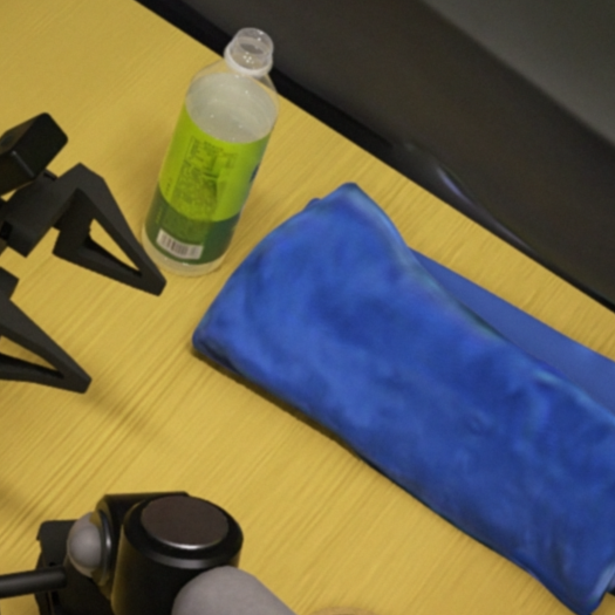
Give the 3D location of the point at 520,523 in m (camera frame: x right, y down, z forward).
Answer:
(0.144, 0.146, 1.692)

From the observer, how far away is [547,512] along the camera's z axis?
1.685m

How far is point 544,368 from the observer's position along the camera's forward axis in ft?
5.797

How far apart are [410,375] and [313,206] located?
16.4 centimetres

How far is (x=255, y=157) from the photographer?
5.566 feet

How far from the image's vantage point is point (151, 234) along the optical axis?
5.803 ft

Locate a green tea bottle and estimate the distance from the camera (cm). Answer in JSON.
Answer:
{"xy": [233, 155], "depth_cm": 168.1}

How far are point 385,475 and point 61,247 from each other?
31.3 cm

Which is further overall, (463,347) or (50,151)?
(463,347)

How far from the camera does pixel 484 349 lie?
69.32 inches

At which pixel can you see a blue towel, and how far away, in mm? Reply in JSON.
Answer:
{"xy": [459, 444], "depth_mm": 1715}

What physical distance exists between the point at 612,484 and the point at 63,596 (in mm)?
437

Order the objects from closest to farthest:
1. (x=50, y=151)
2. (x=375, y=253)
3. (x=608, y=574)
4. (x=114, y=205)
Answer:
(x=50, y=151)
(x=114, y=205)
(x=608, y=574)
(x=375, y=253)

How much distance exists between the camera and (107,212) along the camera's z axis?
4.922 feet

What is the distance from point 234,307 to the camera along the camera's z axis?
68.14 inches

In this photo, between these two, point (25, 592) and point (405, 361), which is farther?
point (405, 361)

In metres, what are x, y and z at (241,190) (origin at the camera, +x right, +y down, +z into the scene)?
(-0.045, -0.080, 1.720)

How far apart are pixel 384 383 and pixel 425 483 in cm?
7.4

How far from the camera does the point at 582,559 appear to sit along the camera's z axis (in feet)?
5.481
